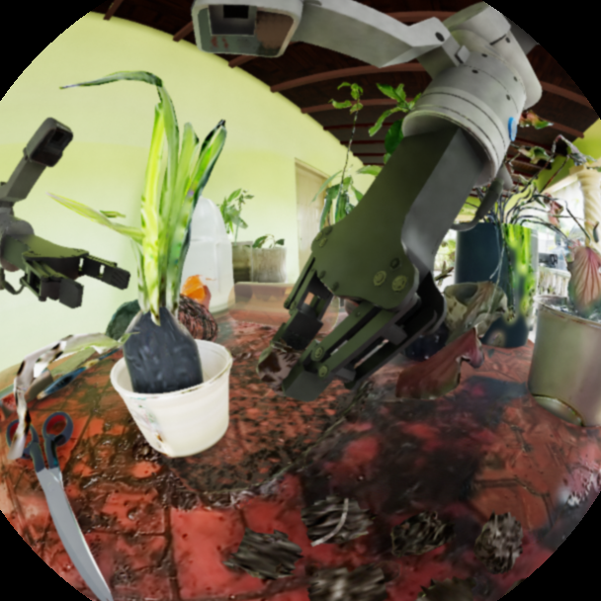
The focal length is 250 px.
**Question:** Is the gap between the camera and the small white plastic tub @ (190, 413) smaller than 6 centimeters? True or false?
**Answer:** False

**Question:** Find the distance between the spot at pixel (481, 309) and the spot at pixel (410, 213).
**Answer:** 25.0 centimeters

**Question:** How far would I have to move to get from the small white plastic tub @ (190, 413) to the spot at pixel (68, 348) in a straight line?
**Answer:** 9.7 centimeters

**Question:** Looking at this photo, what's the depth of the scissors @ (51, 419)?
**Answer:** 13.0 centimeters

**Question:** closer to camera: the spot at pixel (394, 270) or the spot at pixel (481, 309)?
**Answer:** The spot at pixel (394, 270)

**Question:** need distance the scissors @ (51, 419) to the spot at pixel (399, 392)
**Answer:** 33.9 centimeters

